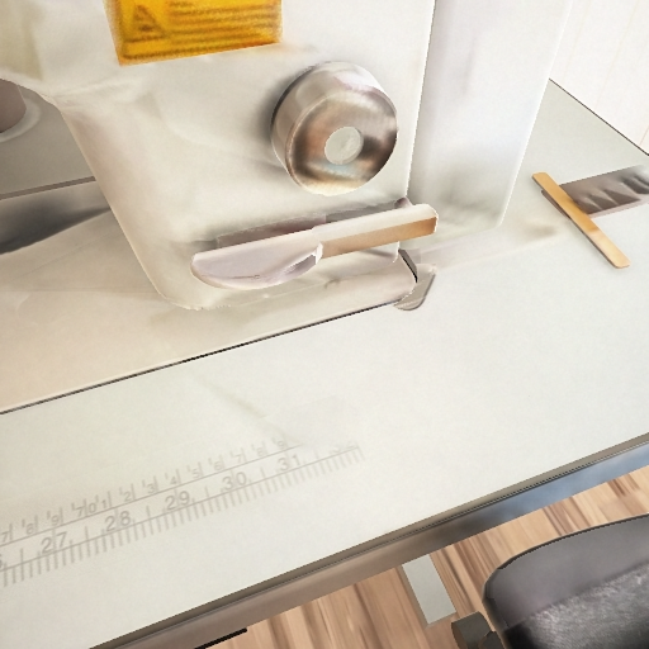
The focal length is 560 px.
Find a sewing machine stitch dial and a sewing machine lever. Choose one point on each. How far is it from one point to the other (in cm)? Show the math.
Sewing machine stitch dial: at (331, 142), depth ≈ 23.8 cm
Sewing machine lever: at (247, 264), depth ≈ 26.4 cm
Gap across the image ≈ 6.2 cm
Depth gap = 26.4 - 23.8 = 2.6 cm
Total distance = sqrt(gap across the image^2 + depth gap^2) = sqrt(6.2^2 + 2.6^2) = 6.7 cm
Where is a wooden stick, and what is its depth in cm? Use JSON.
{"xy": [593, 233], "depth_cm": 35.5}
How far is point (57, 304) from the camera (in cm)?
31.9
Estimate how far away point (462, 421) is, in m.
0.271
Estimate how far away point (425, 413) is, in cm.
27.3
